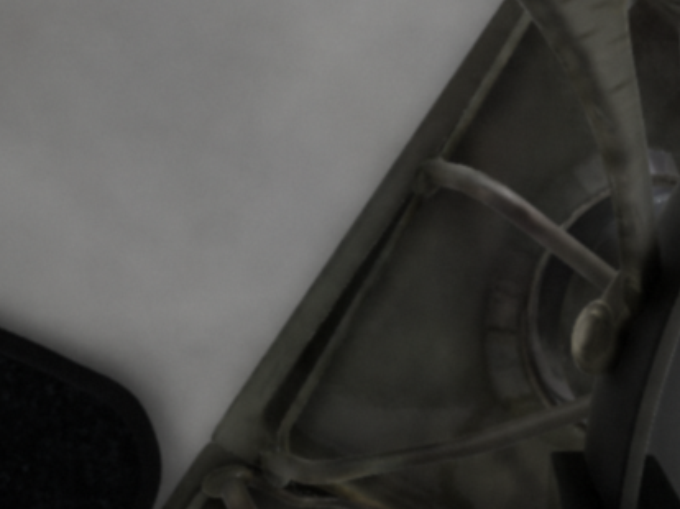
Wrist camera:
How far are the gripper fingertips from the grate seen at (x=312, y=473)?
10 cm

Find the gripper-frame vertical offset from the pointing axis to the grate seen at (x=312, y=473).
3 cm down

